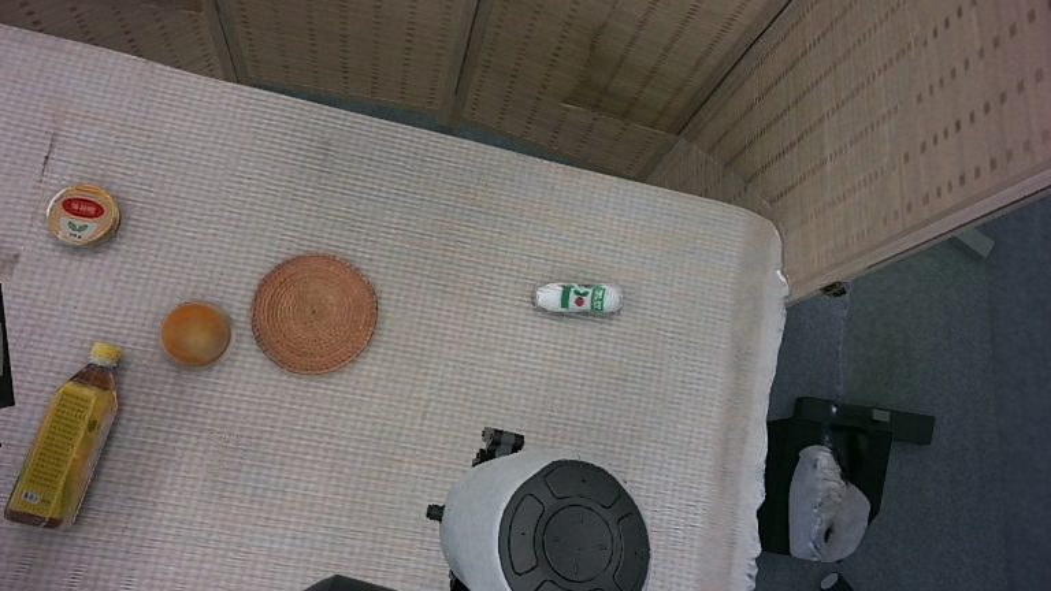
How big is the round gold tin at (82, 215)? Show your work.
Physical span ~ 8.2 cm
Endpoints: (58, 192), (108, 241)
Span in the image = sqrt((108 - 58)**2 + (241 - 192)**2) = 70 px
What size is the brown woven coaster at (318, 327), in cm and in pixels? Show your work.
Physical span ~ 15.8 cm
Endpoints: (250, 313), (377, 313)
Span in the image = 377 - 250 = 127 px
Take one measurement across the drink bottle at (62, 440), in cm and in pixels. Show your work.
Physical span ~ 7.1 cm
Endpoints: (37, 430), (99, 455)
Span in the image = sqrt((99 - 37)**2 + (455 - 430)**2) = 67 px
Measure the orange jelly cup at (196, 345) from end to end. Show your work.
Physical span ~ 8.9 cm
Endpoints: (196, 300), (196, 371)
Span in the image = 371 - 300 = 71 px
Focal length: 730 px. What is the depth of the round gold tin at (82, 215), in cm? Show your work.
Distance from the camera = focal length * physical span / span in the image = 730 * 8.2 / 70 = 85.5 cm
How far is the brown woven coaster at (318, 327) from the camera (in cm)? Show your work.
Distance from the camera = focal length * physical span / span in the image = 730 * 15.8 / 127 = 90.8 cm
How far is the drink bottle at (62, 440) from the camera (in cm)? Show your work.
Distance from the camera = focal length * physical span / span in the image = 730 * 7.1 / 67 = 77.4 cm
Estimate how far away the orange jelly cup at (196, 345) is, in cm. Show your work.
Distance from the camera = focal length * physical span / span in the image = 730 * 8.9 / 71 = 91.5 cm
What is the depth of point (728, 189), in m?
1.360
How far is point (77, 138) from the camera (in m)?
0.946
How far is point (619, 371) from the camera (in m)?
1.007
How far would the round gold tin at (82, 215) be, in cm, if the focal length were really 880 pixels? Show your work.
Distance from the camera = focal length * physical span / span in the image = 880 * 8.2 / 70 = 103.1 cm
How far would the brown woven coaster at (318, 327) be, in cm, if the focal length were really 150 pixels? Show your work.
Distance from the camera = focal length * physical span / span in the image = 150 * 15.8 / 127 = 18.7 cm
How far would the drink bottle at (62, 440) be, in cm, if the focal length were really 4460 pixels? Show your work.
Distance from the camera = focal length * physical span / span in the image = 4460 * 7.1 / 67 = 472.6 cm
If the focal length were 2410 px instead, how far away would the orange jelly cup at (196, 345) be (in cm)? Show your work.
Distance from the camera = focal length * physical span / span in the image = 2410 * 8.9 / 71 = 302.1 cm
